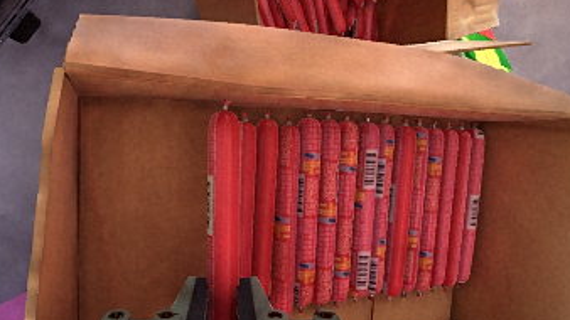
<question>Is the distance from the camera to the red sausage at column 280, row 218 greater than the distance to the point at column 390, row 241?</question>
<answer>no</answer>
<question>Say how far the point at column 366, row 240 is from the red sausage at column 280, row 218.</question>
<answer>about 8.0 centimeters</answer>
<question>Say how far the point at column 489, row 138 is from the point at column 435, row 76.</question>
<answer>about 15.0 centimeters</answer>
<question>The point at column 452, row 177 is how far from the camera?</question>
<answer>about 31.9 centimeters</answer>
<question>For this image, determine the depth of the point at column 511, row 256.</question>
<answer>about 32.6 centimeters</answer>
